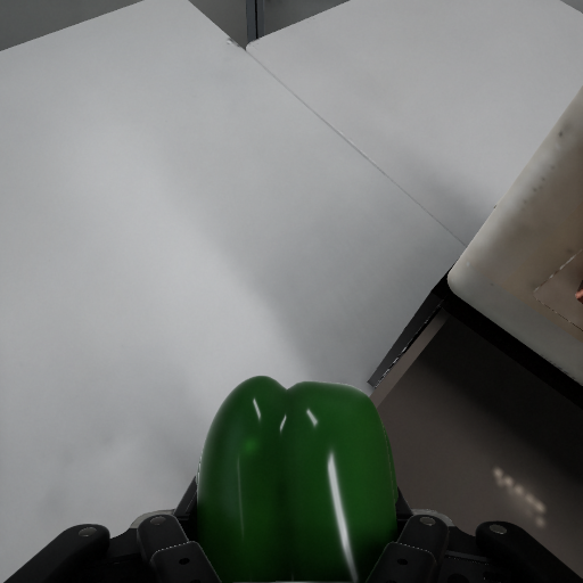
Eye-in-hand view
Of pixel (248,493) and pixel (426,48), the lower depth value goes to pixel (248,493).
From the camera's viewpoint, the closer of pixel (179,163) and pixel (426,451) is pixel (426,451).
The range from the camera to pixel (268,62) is 69.3cm.
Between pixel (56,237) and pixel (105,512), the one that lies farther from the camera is pixel (56,237).
